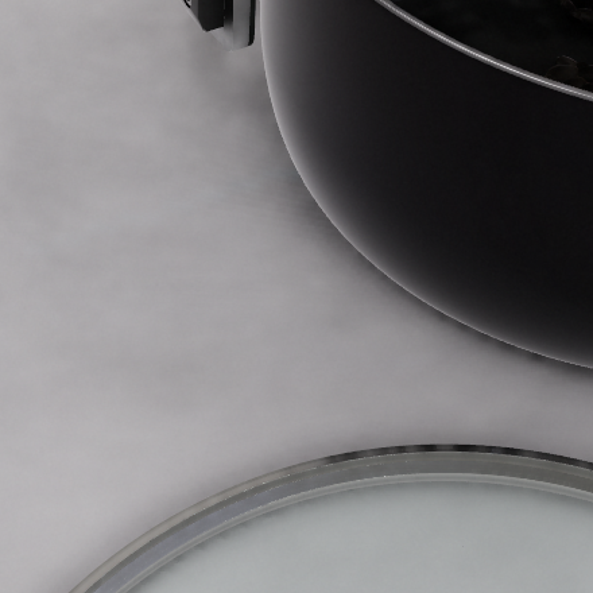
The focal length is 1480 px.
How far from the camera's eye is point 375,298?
1.412 feet

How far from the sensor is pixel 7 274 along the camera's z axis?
1.412ft

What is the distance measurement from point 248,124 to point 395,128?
0.113 meters

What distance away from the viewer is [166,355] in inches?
16.27

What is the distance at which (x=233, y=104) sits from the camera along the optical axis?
19.02 inches

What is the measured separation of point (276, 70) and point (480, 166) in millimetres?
86

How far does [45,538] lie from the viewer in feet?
1.226

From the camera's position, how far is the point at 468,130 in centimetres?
35.5

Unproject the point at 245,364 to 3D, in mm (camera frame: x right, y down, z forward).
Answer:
(-14, 19, 412)

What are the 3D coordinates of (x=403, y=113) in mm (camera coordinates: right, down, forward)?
(27, -45, 367)

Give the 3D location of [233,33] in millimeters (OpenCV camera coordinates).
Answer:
(-15, -64, 359)

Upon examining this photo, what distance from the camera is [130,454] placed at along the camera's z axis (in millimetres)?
391

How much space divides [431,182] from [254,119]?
4.64 inches

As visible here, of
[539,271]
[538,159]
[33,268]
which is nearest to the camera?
[538,159]

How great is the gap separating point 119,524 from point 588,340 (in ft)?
0.429

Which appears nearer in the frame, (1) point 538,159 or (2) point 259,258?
(1) point 538,159

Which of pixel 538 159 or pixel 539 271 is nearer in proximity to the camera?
pixel 538 159

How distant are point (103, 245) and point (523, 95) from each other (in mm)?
153

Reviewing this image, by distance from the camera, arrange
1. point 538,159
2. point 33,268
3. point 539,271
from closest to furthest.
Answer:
1. point 538,159
2. point 539,271
3. point 33,268

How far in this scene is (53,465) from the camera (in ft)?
1.272

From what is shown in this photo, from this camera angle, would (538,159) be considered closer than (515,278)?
Yes

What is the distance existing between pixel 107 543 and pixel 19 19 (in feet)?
0.694

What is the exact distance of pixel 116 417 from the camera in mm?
399
